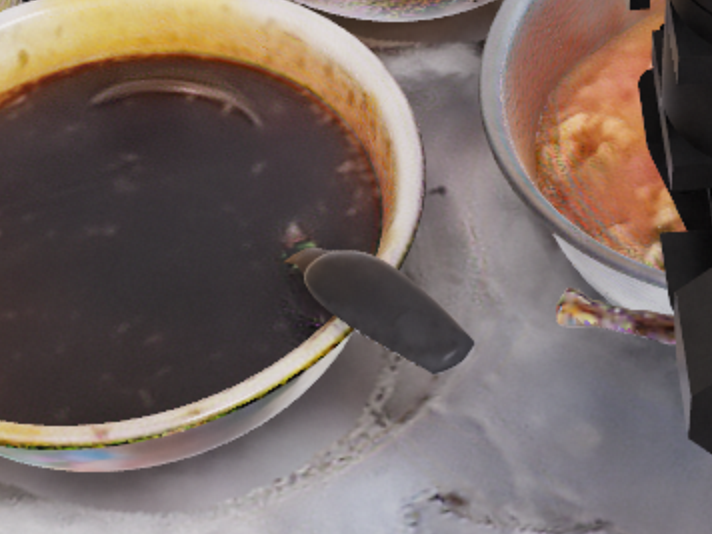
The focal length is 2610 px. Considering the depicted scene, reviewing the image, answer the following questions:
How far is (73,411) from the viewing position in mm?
926

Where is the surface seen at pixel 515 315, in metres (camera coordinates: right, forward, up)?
(0.060, 0.989, -0.018)

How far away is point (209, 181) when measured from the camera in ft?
3.257

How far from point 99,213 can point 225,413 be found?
13.3 centimetres

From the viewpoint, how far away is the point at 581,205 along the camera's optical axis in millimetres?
979

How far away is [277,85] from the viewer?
102.3cm

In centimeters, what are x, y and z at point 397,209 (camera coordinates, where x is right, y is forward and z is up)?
(1.5, 94.1, 2.1)

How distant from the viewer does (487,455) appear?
0.947 metres

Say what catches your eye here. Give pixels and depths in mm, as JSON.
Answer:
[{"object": "brown curved stick", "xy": [601, 315], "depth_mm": 766}, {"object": "black handled ladle", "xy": [411, 319], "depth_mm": 864}]

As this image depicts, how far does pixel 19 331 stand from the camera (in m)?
0.954

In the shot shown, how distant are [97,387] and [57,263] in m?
0.064

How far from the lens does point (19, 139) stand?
3.344 ft

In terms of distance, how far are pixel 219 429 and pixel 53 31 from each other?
199 mm

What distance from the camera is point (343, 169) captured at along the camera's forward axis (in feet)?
3.244

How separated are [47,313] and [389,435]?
13.2 centimetres
